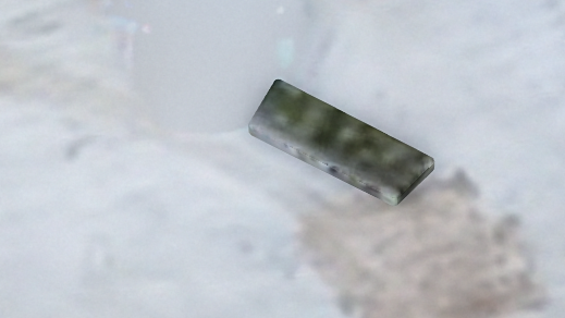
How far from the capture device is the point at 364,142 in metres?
0.431

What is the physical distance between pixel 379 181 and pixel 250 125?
0.026 meters

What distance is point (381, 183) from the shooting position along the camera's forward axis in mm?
427

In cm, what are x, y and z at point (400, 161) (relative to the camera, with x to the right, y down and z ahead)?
(2.1, 0.0, 42.9)

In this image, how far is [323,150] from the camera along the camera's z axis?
0.430 m

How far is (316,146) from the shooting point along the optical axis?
1.412 ft

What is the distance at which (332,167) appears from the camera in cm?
42.9

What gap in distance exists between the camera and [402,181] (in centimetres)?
42.7

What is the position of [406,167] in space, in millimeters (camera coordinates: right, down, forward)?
(22, 1, 428)

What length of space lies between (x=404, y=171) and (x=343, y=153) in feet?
0.037

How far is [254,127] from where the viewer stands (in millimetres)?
433

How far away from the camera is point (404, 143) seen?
43.1 centimetres

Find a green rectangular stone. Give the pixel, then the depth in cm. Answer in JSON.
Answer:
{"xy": [360, 154], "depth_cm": 42.9}
